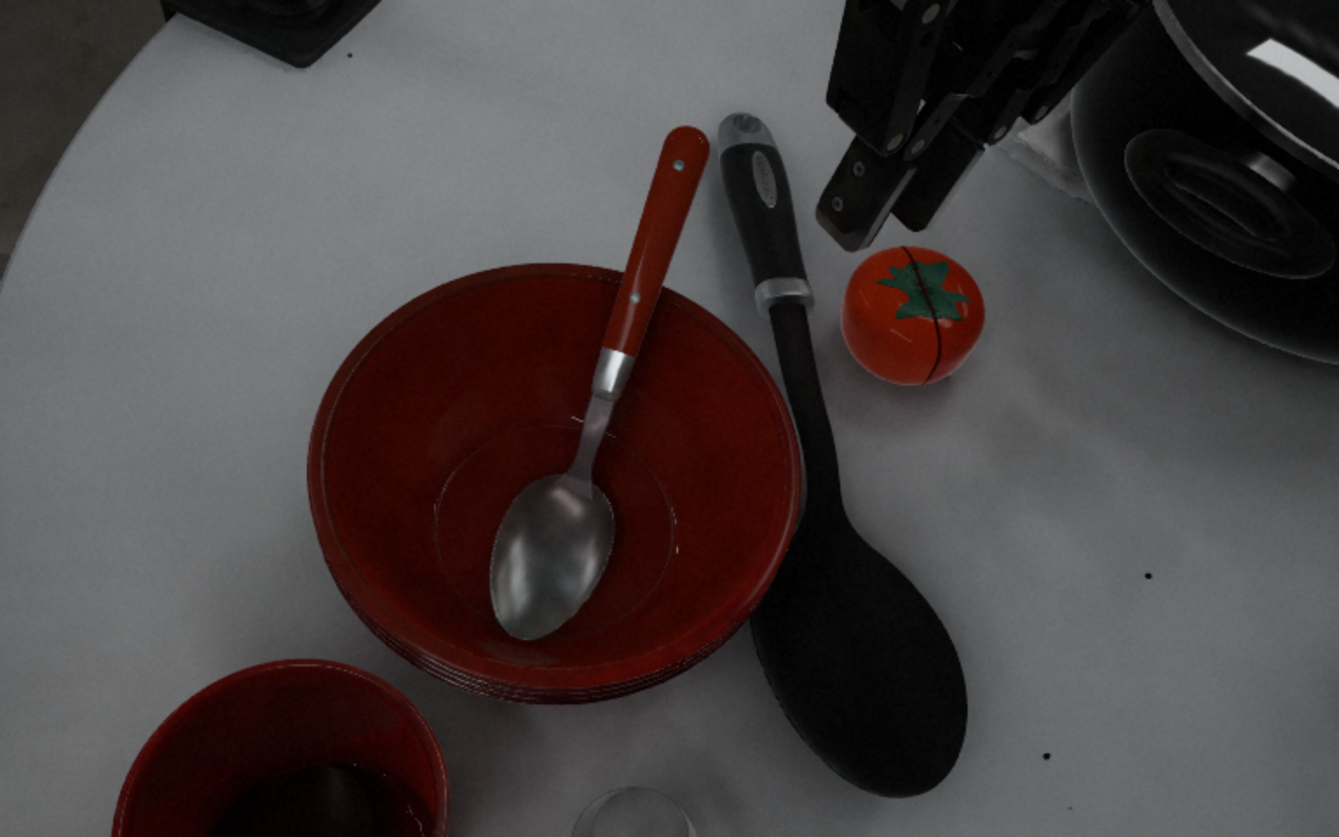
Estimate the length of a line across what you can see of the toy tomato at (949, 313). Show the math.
Actual size ≈ 5.0 cm
Edge pixels: (939, 252), (958, 367)
Size in the image = √((958 - 939)² + (367 - 252)²) = 117 px
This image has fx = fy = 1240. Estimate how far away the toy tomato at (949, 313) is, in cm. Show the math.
Distance from the camera = focal length · actual size / size in the image = 1240 · 5.0 / 117 = 53.0 cm
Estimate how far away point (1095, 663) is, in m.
0.470
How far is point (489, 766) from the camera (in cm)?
42.4
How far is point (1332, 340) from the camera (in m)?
0.508
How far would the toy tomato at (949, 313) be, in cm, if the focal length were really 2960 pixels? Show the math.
Distance from the camera = focal length · actual size / size in the image = 2960 · 5.0 / 117 = 126.5 cm
